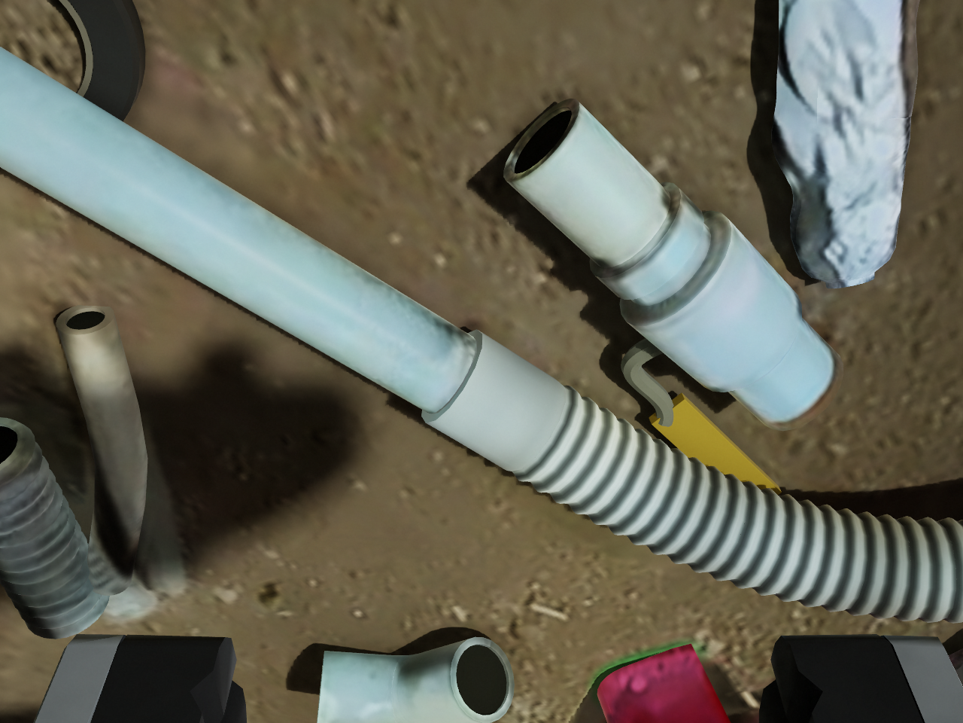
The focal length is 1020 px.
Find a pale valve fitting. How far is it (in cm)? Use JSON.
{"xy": [715, 287], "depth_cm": 29.7}
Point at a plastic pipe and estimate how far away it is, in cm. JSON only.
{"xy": [377, 321], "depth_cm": 31.2}
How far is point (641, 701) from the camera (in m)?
0.45
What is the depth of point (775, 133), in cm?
29.6
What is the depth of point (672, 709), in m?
0.44
